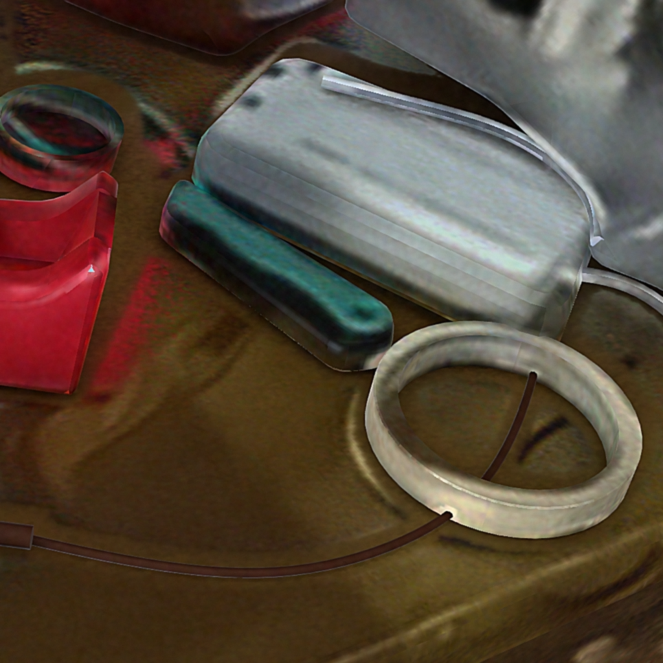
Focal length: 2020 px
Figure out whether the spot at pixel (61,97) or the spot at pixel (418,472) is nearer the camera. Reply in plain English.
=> That would be the spot at pixel (418,472).
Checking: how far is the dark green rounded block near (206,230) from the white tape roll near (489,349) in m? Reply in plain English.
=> Just about 0.105 meters.
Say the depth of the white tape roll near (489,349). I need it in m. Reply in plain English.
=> Depth: 0.685 meters.
